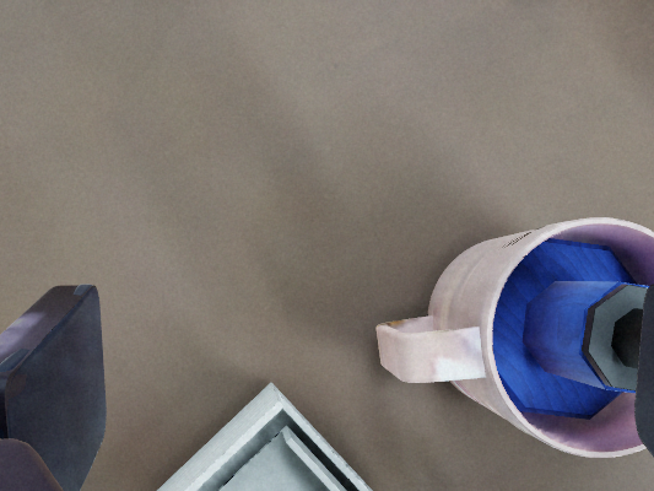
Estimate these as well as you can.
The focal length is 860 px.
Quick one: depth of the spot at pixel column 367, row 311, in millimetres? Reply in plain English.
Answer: The estimated depth of the spot at pixel column 367, row 311 from the camera is 382 mm.
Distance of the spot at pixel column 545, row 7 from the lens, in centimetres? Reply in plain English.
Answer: The spot at pixel column 545, row 7 has a depth from the camera of 39.7 cm.
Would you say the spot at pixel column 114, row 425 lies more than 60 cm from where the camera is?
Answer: no
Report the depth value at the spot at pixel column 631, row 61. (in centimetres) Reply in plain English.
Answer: The distance from the camera to the spot at pixel column 631, row 61 is 40.1 cm.
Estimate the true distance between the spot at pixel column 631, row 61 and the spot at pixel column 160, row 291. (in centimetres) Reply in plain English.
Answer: Going straight from the spot at pixel column 631, row 61 to the spot at pixel column 160, row 291 covers 24.0 cm.
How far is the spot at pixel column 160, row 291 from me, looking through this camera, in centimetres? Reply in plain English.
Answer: The distance between the lens and the spot at pixel column 160, row 291 is 37.2 cm.
